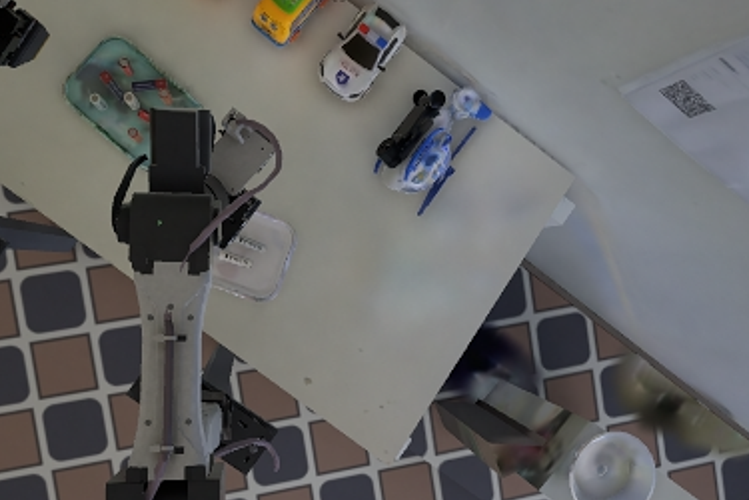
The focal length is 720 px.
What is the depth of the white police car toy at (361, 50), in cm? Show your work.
Actual span: about 13.7 cm
Edge pixels: (333, 91), (389, 12)
Span in the image = sqrt((389 - 333)^2 + (91 - 12)^2) = 97 px
Distance from the camera = focal length * actual span / span in the image = 720 * 13.7 / 97 = 101.7 cm
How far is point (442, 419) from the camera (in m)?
1.846
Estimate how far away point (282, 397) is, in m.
1.812
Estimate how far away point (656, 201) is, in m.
1.015
